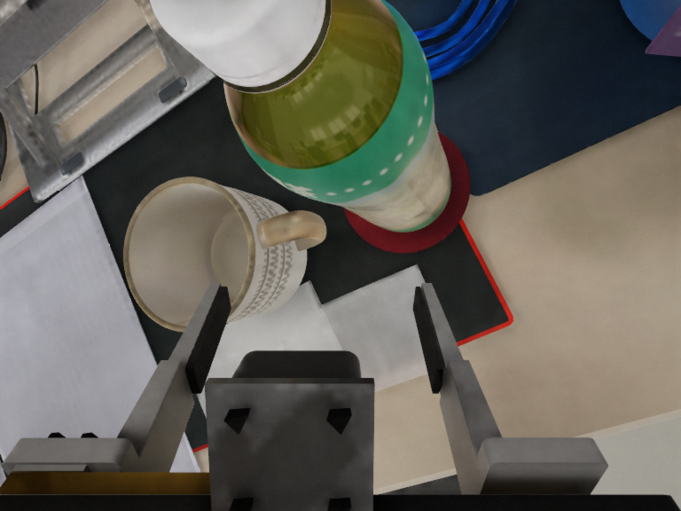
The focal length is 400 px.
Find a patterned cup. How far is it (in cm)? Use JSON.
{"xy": [255, 250], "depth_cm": 21.2}
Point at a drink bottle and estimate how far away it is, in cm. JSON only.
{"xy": [368, 75], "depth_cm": 9.1}
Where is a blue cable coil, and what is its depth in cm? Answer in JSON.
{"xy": [453, 63], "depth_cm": 25.3}
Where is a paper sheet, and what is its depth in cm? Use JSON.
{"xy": [60, 201], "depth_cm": 36.1}
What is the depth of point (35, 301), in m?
0.368
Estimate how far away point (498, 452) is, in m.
0.092
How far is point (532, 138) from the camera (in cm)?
24.6
